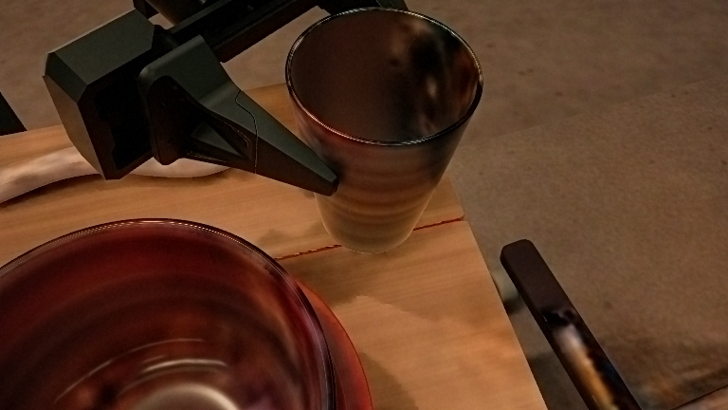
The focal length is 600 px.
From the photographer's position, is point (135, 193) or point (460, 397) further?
point (135, 193)

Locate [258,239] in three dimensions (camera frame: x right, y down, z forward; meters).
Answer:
(-0.059, 0.019, 0.330)

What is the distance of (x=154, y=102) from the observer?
0.22 m

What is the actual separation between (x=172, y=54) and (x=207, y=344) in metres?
0.12

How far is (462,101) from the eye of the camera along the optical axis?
0.24 metres

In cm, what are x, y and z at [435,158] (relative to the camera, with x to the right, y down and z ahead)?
(2.7, -1.7, 22.2)

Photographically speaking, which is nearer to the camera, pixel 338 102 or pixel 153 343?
pixel 153 343

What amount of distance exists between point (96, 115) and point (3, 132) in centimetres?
52.9

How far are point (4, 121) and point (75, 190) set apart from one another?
15.18 inches

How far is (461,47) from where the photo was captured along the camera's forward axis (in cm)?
23.9

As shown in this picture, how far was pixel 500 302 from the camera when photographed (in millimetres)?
301

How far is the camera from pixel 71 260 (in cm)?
22.0

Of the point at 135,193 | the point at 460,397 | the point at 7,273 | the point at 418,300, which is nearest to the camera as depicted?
the point at 7,273

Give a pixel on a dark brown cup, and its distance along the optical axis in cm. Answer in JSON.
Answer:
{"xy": [389, 149], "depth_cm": 20.7}

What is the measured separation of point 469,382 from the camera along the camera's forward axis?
0.28 m

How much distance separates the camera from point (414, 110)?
0.28 m

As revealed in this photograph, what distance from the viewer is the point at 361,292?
307 millimetres

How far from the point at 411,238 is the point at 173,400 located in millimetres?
146
